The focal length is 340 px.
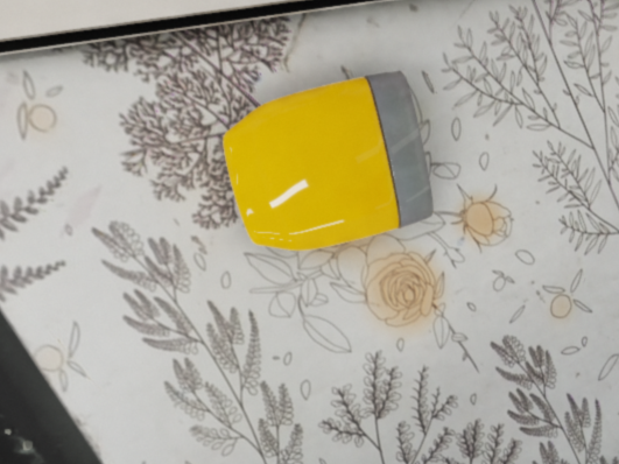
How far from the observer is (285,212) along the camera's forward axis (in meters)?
0.088

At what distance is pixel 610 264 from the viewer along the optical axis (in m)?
0.129

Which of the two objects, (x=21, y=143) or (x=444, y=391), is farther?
(x=444, y=391)

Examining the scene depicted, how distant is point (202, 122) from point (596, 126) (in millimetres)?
142

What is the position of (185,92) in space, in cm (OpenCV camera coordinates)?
(-3.8, -4.4, 10.2)

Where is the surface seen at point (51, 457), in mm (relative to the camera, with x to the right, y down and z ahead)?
(-91, 79, 127)

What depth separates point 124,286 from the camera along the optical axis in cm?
10.9

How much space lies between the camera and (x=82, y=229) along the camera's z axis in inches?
4.12

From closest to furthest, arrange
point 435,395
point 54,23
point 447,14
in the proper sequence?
point 54,23, point 447,14, point 435,395

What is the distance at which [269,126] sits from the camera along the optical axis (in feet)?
0.278

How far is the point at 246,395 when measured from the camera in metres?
0.119

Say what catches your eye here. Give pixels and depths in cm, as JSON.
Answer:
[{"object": "yellow rounded block", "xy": [308, 163], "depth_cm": 8.6}]

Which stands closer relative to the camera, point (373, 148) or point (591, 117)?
point (373, 148)

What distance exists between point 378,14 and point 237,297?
0.342 ft

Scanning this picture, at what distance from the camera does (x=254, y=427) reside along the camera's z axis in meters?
0.122

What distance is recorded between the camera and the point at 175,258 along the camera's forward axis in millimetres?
109

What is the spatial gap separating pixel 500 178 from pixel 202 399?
12.9 cm

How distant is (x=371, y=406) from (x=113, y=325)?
0.092 metres
